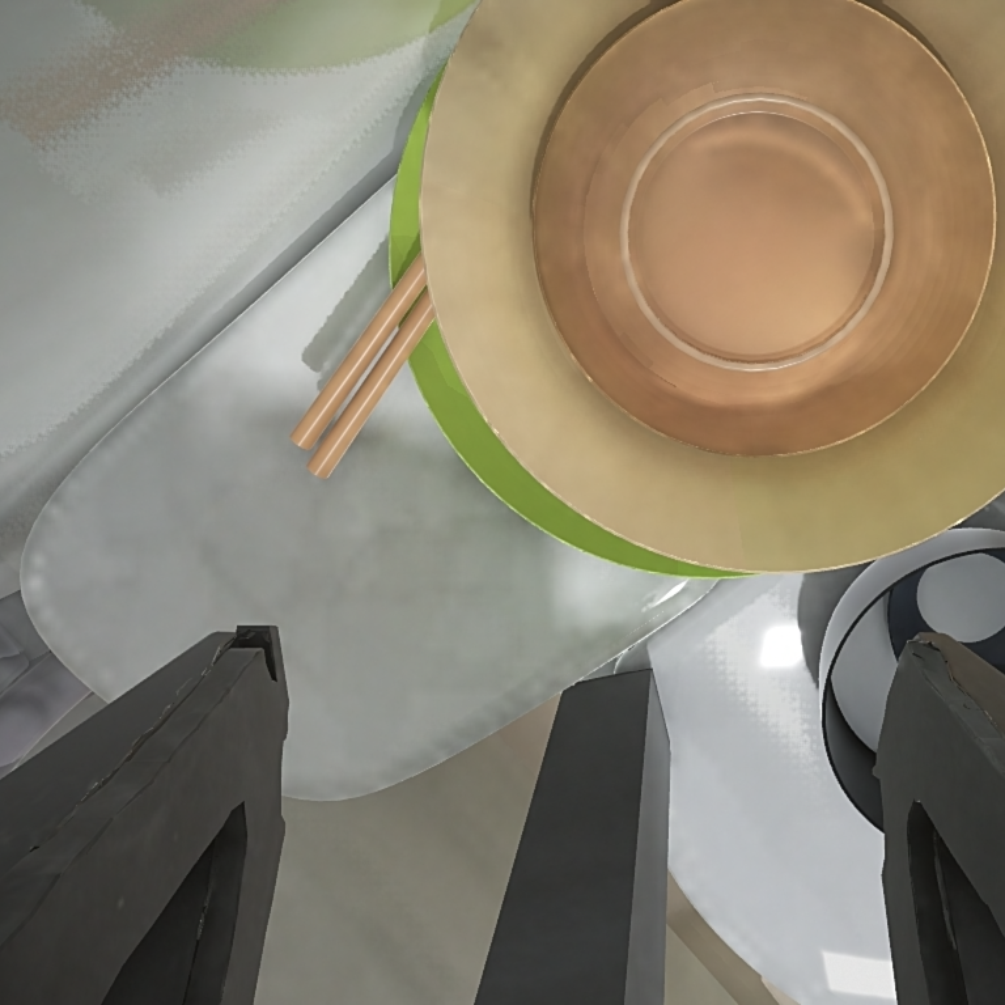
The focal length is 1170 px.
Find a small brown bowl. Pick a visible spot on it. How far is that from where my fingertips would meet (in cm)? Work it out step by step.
Where the fingertips would meet: pixel (584, 691), depth ≈ 9.8 cm
Small brown bowl: pixel (853, 244), depth ≈ 34.6 cm
Ahead = object depth - fingertip depth = 34.6 - 9.8 = 24.8 cm
Right of the fingertips ≈ 6.8 cm
Down from the fingertips ≈ -9.2 cm
Distance = sqrt(ahead^2 + right^2 + down^2) = sqrt(24.8^2 + 6.8^2 + (-9.2)^2) = 27.3 cm
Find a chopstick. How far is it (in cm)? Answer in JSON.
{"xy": [377, 329], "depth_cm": 34.8}
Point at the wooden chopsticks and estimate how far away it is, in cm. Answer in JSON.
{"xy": [420, 316], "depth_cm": 34.6}
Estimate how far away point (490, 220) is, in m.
0.308
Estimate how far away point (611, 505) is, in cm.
29.5
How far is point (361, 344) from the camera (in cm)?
34.9
